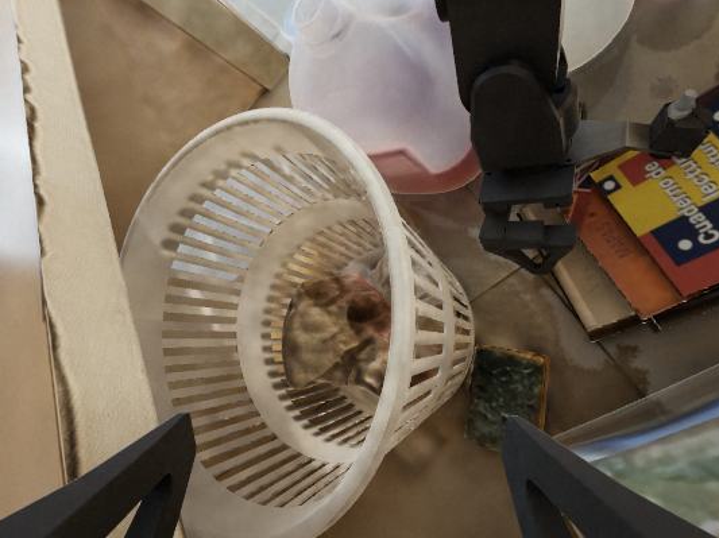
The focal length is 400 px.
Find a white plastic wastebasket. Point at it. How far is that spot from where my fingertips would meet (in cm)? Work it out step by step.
Where the fingertips would meet: at (346, 432), depth ≈ 10.8 cm
White plastic wastebasket: at (219, 517), depth ≈ 26.3 cm
Ahead = object depth − fingertip depth = 26.3 − 10.8 = 15.5 cm
Right of the fingertips ≈ -7.9 cm
Down from the fingertips ≈ 11.9 cm
Distance = √(ahead² + right² + down²) = √(15.5² + (-7.9)² + 11.9²) = 21.1 cm
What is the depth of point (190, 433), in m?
0.11
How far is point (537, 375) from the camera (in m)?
0.38
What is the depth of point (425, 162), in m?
0.41
